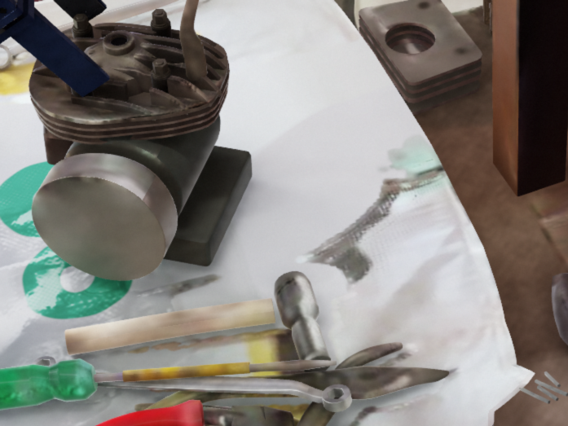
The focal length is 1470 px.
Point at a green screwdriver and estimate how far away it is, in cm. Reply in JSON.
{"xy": [17, 385], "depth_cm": 107.4}
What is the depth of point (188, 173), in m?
1.144
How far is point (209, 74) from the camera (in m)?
1.119
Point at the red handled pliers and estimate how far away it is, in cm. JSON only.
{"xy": [261, 424], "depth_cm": 105.6}
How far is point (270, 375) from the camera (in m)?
1.086
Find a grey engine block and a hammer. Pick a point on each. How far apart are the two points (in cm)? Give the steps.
Grey engine block: pixel (154, 103), depth: about 110.3 cm
Hammer: pixel (231, 314), depth: about 112.2 cm
Gap in the image plane: about 16.9 cm
Depth gap = 112.2 - 110.3 = 1.9 cm
Straight-line distance = sqrt(gap in the image plane^2 + depth gap^2) = sqrt(16.9^2 + 1.9^2) = 17.0 cm
